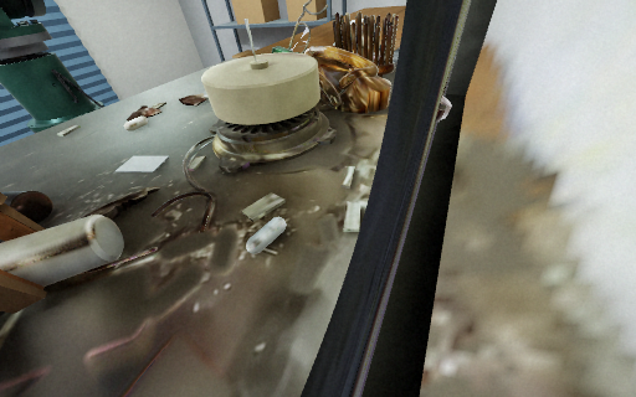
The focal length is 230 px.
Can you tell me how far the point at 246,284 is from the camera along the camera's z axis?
12.3cm

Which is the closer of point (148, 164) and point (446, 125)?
point (148, 164)

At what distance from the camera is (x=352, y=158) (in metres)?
0.201

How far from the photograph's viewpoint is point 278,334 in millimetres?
98

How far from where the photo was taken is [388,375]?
67.8cm

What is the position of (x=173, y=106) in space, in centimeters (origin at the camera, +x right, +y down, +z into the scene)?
(-21.0, -13.5, 33.9)

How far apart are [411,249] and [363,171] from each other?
896mm

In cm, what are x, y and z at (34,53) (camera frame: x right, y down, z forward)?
(-52.7, -26.9, 43.3)

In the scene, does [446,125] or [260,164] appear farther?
[446,125]

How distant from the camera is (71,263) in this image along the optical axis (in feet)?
0.400

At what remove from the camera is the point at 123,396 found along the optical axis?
0.304 feet

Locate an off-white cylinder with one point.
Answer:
(52,263)

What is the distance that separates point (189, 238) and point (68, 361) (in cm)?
7.1

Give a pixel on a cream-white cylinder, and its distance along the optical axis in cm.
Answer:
[268, 87], 17.3 cm

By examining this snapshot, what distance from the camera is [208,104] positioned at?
330 millimetres

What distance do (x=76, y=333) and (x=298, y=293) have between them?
109mm

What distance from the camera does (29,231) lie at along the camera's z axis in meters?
0.132

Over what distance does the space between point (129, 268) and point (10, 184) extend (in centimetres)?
20.4

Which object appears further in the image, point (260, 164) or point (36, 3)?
point (36, 3)
